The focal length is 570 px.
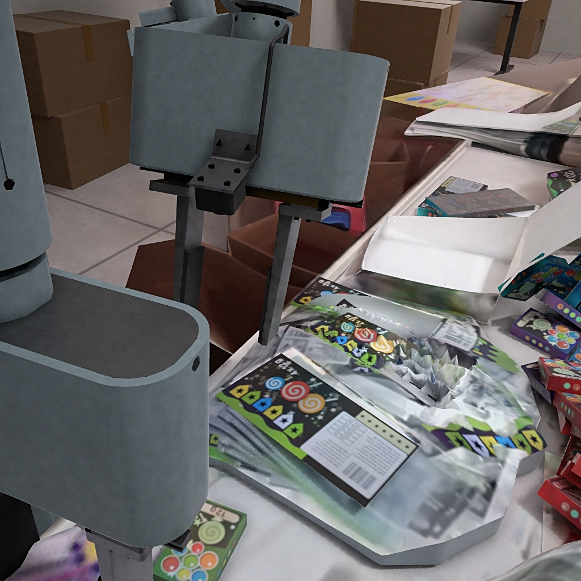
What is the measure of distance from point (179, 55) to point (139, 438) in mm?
246

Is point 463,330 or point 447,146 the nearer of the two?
point 463,330

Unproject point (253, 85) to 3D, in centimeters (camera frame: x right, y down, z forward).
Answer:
(-2.1, -12.0, 33.5)

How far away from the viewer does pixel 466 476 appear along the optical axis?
507 millimetres

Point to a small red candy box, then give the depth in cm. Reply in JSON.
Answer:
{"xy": [554, 369], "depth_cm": 62.8}

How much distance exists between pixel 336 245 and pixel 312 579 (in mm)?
1039

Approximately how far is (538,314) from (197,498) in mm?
645

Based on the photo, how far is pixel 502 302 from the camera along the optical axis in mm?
820

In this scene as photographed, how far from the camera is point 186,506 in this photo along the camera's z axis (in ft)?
0.705

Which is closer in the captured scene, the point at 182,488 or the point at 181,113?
the point at 182,488

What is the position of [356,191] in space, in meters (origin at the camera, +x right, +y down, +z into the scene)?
(0.040, -0.060, 0.346)

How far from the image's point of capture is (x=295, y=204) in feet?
1.154

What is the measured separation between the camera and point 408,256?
3.017 ft

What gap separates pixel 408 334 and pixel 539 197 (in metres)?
0.648

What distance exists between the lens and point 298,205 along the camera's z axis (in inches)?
13.83

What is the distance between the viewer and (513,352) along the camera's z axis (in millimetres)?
723

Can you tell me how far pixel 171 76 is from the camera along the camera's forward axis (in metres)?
0.346

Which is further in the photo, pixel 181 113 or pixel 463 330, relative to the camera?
pixel 463 330
